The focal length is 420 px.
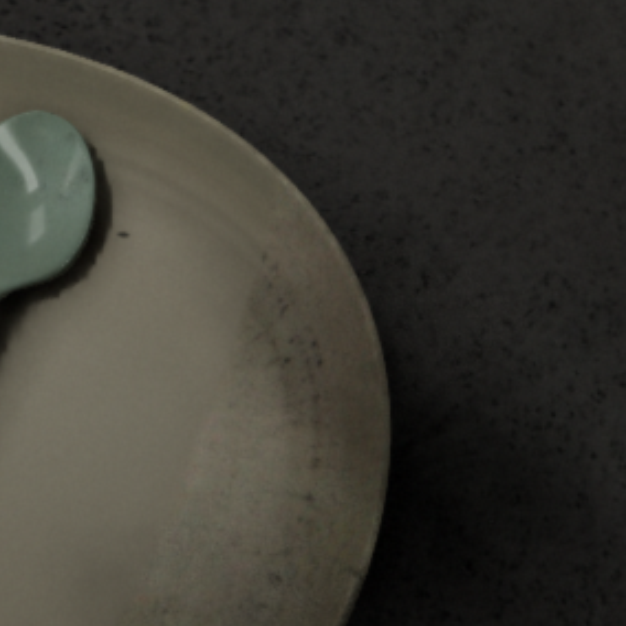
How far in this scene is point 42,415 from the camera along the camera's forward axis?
13.1cm

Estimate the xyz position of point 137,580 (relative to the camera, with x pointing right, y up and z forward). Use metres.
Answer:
(-0.042, -0.073, 0.110)

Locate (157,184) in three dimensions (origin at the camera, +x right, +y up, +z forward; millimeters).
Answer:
(-38, 30, 154)

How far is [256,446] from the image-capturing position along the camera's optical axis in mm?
124

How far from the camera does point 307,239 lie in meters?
0.131

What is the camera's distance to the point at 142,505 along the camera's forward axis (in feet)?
0.389

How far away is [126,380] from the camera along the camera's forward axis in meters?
0.134

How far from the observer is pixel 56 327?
14.2 cm

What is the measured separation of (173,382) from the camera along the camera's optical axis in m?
0.134

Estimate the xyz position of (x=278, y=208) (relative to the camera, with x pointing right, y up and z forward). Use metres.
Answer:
(-0.004, 0.023, 0.137)

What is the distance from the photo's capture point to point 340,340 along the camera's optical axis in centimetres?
12.3

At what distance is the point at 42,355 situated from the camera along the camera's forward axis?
0.138m
